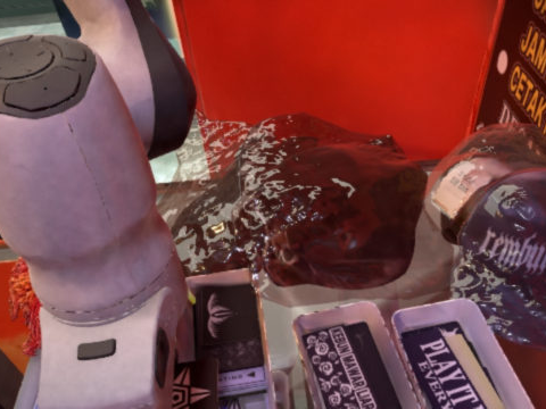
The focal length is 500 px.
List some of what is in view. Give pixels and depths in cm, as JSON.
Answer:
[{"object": "black sticker cards", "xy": [232, 359], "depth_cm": 48.7}, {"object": "rose stickers", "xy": [349, 374], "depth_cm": 47.4}, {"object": "white sticker tray", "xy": [449, 309], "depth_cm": 50.1}]

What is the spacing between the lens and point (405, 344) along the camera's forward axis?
1.610ft

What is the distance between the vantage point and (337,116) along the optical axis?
96.3cm

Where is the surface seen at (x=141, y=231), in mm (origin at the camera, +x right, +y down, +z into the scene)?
(-73, 15, 279)

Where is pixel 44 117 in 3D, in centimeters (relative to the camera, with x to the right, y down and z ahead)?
(-10.0, -3.8, 22.1)

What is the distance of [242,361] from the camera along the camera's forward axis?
48.5cm

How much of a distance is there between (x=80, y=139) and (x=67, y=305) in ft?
0.336

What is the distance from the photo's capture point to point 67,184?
23.5 centimetres

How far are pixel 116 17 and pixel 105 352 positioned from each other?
0.215m

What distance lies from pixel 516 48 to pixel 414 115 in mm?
232

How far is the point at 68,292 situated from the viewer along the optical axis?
0.276 m

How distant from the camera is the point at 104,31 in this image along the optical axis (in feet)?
1.108

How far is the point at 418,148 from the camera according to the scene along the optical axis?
103.7 centimetres

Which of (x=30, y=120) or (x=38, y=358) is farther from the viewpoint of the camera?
(x=38, y=358)

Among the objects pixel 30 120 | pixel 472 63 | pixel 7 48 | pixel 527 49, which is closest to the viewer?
pixel 30 120

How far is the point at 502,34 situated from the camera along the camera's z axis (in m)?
0.825

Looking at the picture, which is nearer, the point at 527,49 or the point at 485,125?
the point at 527,49

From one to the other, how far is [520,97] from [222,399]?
2.090 ft
